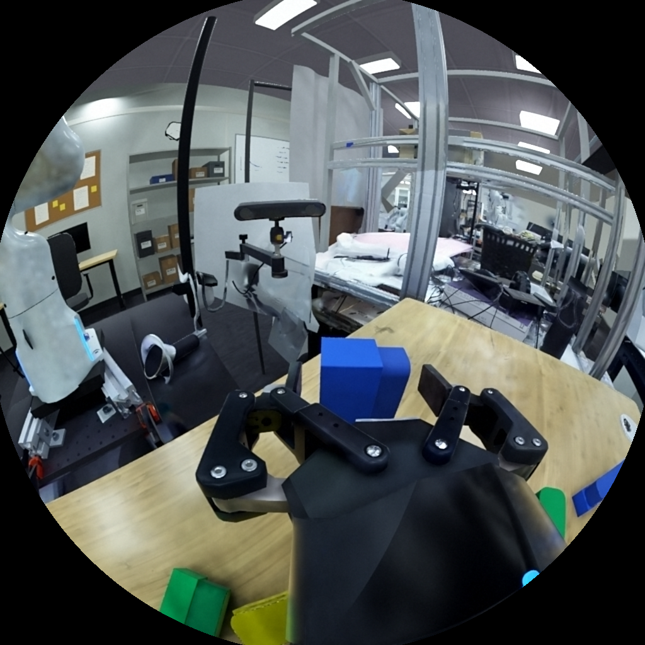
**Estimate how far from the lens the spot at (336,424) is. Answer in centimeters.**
~8.0 centimetres

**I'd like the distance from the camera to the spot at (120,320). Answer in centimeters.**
~47.7 centimetres

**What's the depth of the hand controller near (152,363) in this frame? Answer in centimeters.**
~33.7 centimetres

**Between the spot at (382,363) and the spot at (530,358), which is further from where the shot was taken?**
The spot at (530,358)

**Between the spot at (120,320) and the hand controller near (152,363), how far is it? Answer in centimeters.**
~31.1 centimetres

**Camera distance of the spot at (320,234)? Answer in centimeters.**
~114.0 centimetres

